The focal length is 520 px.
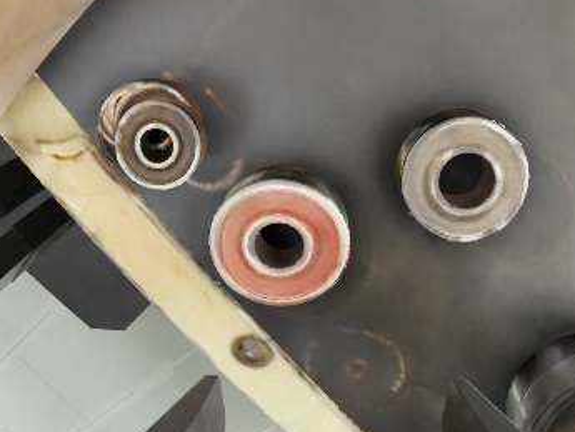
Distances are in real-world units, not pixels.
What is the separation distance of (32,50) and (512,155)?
12.5cm

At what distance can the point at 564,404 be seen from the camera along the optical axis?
0.439ft

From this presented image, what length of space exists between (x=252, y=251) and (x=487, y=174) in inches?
2.62

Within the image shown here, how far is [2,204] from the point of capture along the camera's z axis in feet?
2.411

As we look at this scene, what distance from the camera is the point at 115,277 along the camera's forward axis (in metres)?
1.106

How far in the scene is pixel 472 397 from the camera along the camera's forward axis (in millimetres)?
91

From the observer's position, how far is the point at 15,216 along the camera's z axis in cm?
107.0

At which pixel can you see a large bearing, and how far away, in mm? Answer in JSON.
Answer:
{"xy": [532, 407], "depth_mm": 141}

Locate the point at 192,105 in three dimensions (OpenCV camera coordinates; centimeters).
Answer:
(-2.3, -2.7, 12.5)

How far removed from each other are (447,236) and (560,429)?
68 millimetres

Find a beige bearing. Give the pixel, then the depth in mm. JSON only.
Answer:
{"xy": [437, 134], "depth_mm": 125}

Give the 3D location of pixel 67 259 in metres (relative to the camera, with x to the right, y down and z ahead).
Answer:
(-0.492, 0.086, 1.099)

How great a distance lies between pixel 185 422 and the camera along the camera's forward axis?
8.3cm

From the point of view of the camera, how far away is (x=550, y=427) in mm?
134

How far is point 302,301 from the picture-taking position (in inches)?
5.59
